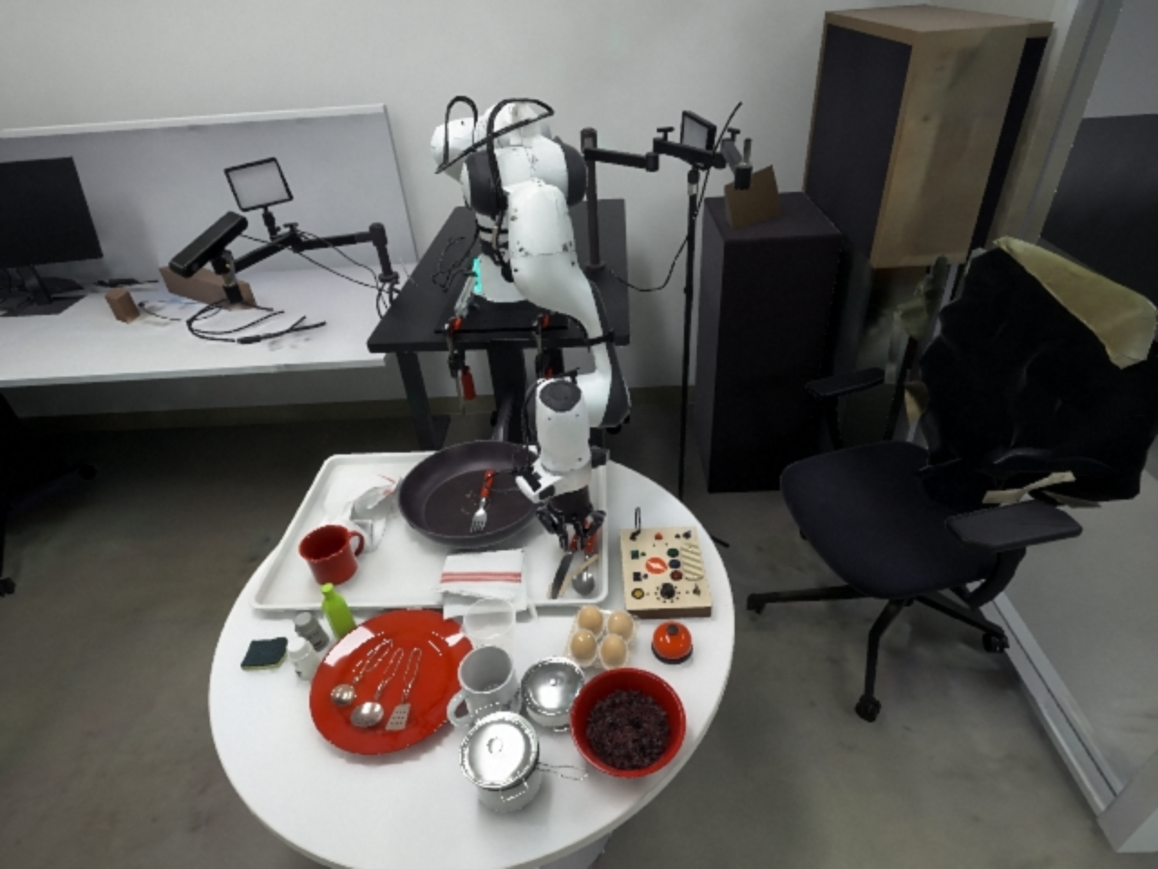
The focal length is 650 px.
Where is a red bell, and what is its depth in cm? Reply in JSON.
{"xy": [664, 647], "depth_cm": 103.5}
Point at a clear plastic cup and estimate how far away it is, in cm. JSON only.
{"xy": [491, 611], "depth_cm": 108.7}
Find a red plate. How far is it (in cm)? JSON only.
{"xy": [424, 710], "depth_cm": 100.5}
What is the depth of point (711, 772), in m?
1.627
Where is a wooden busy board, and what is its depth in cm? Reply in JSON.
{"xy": [646, 571], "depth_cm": 117.3}
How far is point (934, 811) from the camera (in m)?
1.521
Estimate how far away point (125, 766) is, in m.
1.735
